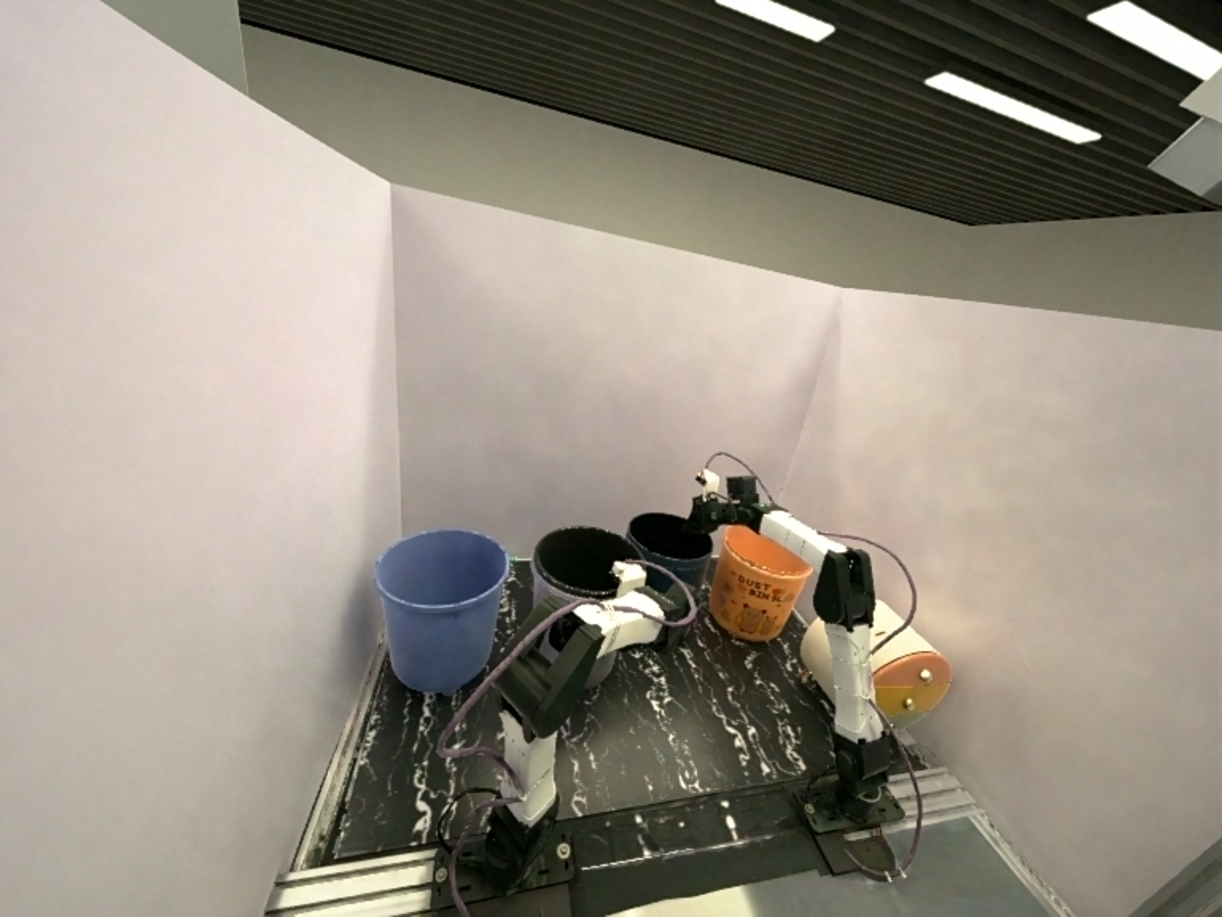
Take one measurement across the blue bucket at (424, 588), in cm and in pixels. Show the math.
Actual size ≈ 22.7 cm
Edges: (380, 596), (496, 622)
Size in pixels = √((496 - 380)² + (622 - 596)²) = 119 px
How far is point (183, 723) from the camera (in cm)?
39.3
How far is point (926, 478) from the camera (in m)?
0.981
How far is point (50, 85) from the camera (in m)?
0.269
